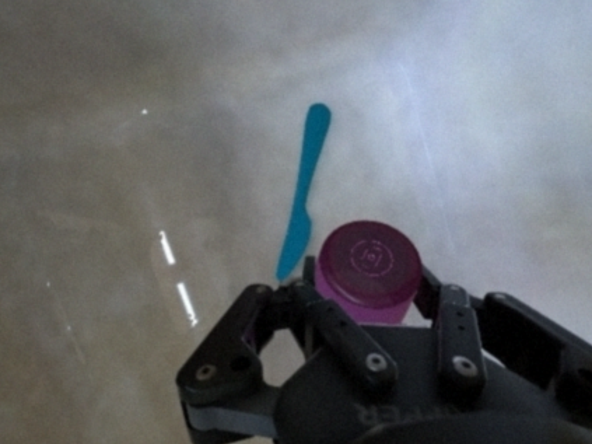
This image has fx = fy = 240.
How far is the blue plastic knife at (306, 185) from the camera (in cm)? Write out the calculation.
True size: about 16.6 cm
Endpoints: (289, 274), (322, 103)
Size in the image = sqrt((322 - 289)^2 + (274 - 103)^2) = 174 px
Distance from the camera = focal length * true size / size in the image = 240 * 16.6 / 174 = 22.9 cm
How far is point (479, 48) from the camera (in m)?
0.186
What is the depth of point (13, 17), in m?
0.135
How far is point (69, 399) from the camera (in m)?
0.207
